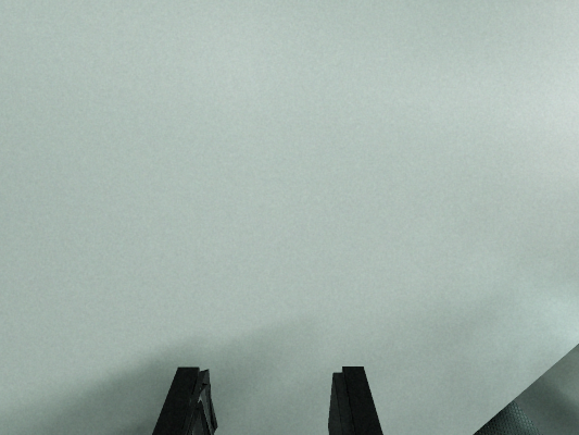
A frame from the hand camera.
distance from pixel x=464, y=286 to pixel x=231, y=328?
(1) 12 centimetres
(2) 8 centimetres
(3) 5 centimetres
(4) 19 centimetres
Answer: 4
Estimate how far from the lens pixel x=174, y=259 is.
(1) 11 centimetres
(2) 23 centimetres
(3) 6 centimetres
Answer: 1
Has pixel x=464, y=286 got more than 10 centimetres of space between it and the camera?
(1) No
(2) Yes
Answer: 2
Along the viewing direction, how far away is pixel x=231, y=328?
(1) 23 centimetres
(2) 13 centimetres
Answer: 2
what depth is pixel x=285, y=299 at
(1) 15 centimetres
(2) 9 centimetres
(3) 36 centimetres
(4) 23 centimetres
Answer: 1
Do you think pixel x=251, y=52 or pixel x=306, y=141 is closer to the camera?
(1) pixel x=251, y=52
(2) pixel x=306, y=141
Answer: 1
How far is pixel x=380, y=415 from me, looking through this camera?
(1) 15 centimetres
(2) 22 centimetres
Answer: 2
